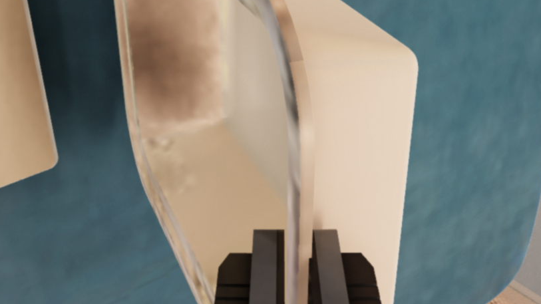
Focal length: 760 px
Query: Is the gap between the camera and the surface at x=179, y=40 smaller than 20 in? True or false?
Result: true
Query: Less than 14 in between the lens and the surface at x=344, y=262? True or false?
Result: true
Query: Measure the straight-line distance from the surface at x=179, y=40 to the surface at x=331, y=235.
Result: 6.5 in
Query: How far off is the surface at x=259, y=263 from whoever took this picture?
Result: 5.9 in
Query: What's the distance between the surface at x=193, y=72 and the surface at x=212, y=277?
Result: 3.8 in
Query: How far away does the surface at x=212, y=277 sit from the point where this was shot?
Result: 9.8 in
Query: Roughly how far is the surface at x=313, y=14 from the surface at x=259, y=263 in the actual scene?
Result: 2.3 in
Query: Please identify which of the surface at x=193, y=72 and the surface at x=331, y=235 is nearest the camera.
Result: the surface at x=331, y=235
